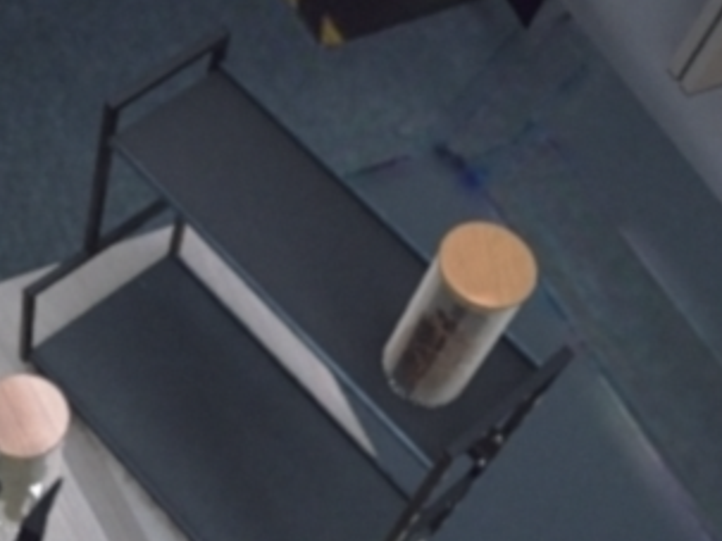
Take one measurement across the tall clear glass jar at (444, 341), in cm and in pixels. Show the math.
Real span ≈ 6.2 cm
Edges: (405, 317), (478, 362)
Span in the image = √((478 − 405)² + (362 − 317)²) = 86 px
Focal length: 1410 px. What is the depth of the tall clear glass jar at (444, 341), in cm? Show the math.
Depth = focal length × real span / span in the image = 1410 × 6.2 / 86 = 101.7 cm
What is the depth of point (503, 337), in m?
1.112
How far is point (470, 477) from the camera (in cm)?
125.1
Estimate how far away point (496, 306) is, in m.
0.944
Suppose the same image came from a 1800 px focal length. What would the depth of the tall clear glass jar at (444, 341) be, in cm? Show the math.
Depth = focal length × real span / span in the image = 1800 × 6.2 / 86 = 129.8 cm
